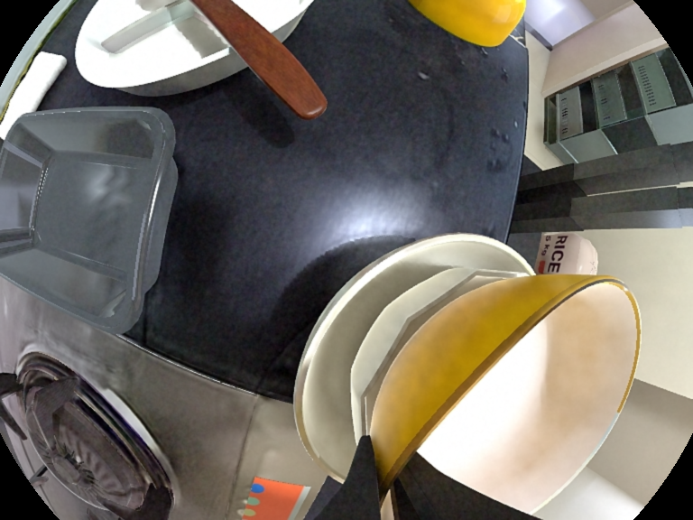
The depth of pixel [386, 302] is 16 cm.
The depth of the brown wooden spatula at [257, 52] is 10 cm.
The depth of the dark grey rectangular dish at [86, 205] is 12 cm.
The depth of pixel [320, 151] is 16 cm.
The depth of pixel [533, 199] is 62 cm.
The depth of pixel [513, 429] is 12 cm.
